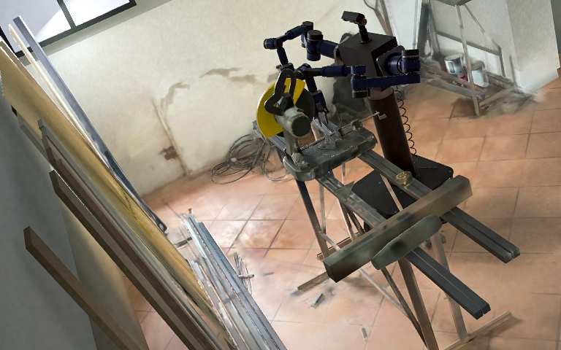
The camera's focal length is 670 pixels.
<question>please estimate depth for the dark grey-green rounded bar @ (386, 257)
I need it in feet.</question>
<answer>8.3 feet</answer>
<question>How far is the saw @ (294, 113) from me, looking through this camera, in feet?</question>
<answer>10.3 feet</answer>
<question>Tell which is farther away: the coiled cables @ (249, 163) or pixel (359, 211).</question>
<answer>the coiled cables @ (249, 163)</answer>
